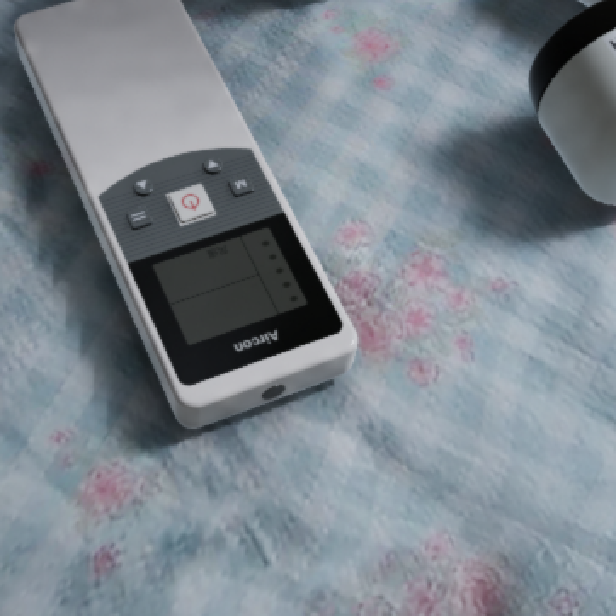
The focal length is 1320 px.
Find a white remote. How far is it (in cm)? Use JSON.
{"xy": [167, 242], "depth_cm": 38.0}
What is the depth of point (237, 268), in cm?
37.6
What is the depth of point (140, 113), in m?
0.41
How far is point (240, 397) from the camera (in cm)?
35.9
